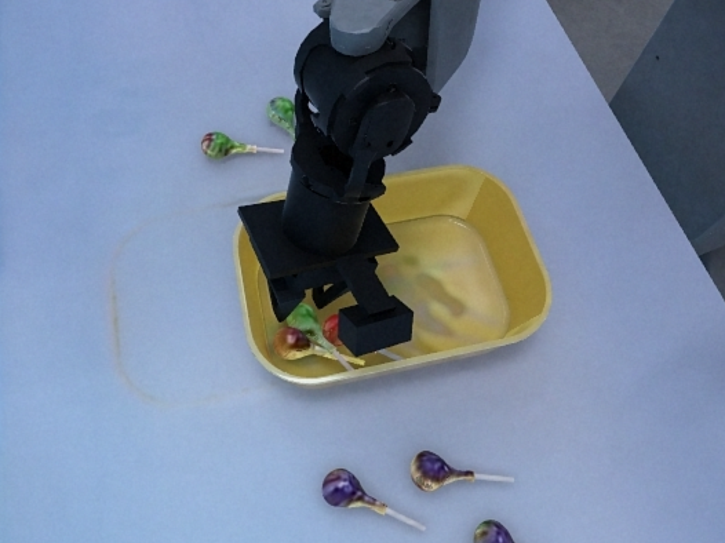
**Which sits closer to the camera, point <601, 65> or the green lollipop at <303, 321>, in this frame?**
green lollipop at <303, 321>

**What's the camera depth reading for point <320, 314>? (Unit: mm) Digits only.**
514

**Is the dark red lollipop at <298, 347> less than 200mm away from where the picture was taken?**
no

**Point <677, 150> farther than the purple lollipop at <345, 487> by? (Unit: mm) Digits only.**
189

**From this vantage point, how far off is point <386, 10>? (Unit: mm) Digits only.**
303

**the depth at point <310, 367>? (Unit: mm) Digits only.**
493

